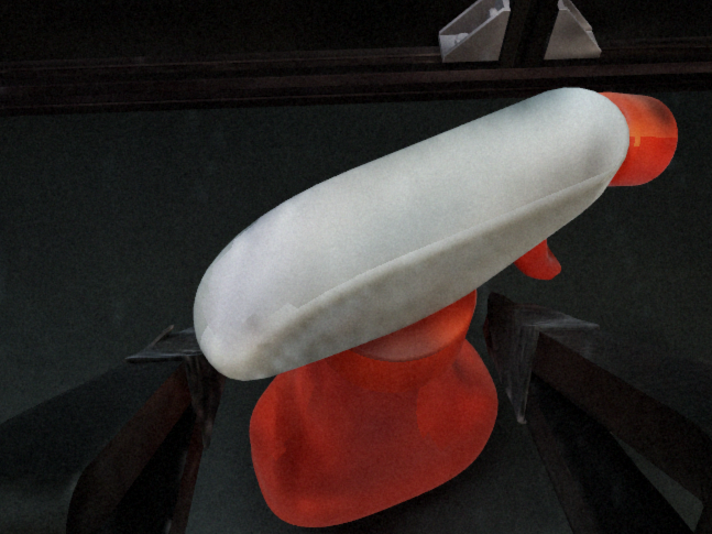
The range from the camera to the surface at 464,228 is 10.5 centimetres.
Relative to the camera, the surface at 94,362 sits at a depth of 23.9 centimetres.
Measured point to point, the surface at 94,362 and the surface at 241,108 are 15.0 centimetres apart.
